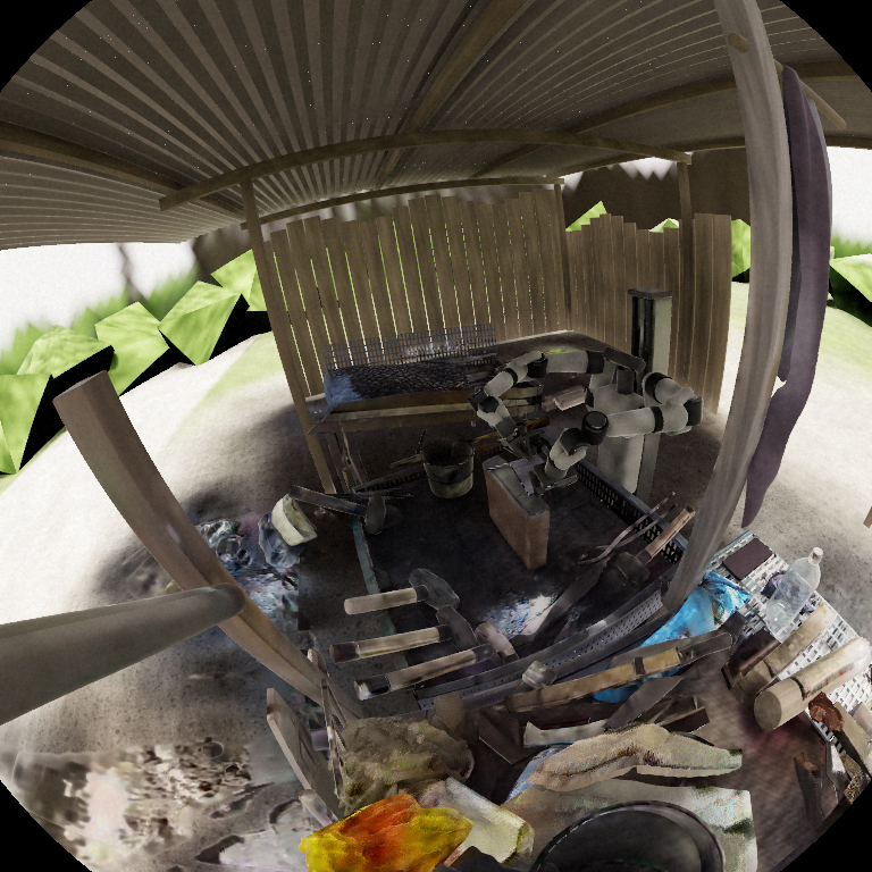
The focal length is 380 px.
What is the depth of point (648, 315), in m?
1.071
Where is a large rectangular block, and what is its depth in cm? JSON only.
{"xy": [526, 525], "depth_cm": 104.9}
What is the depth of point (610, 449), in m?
1.317
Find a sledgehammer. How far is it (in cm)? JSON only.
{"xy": [460, 631], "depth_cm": 90.7}
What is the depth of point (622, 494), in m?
1.230
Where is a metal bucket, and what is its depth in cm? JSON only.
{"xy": [451, 460], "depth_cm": 152.3}
